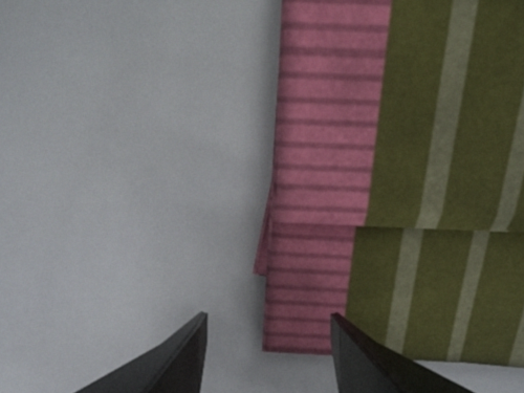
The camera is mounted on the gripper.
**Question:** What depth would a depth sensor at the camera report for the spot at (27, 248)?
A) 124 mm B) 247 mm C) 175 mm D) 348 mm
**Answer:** A

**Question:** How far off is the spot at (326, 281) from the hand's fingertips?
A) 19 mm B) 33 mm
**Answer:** B

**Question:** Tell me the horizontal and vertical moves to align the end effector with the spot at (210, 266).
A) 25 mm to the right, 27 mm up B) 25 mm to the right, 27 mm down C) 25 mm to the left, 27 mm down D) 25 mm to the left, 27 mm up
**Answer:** D

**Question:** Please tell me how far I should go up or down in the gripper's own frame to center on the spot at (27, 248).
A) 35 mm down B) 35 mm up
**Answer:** B

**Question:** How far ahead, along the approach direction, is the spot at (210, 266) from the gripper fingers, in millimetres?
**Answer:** 19 mm

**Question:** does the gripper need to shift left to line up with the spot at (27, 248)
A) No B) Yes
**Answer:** B

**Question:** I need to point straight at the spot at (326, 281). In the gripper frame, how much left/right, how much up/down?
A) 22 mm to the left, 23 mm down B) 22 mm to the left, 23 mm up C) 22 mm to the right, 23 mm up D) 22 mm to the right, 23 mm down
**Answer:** C

